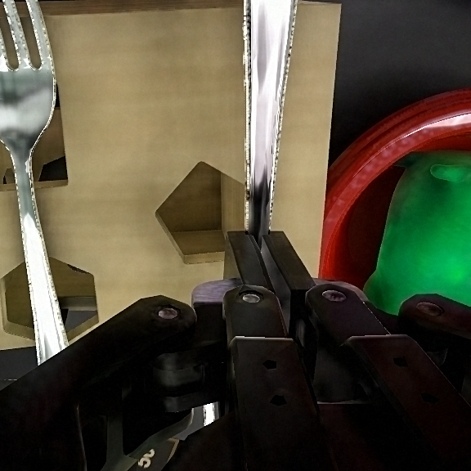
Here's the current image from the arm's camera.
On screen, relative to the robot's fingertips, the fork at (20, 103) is higher.
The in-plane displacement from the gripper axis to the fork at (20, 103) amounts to 71 mm to the left and 39 mm up.
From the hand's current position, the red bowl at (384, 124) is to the right.
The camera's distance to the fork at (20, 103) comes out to 188 mm.
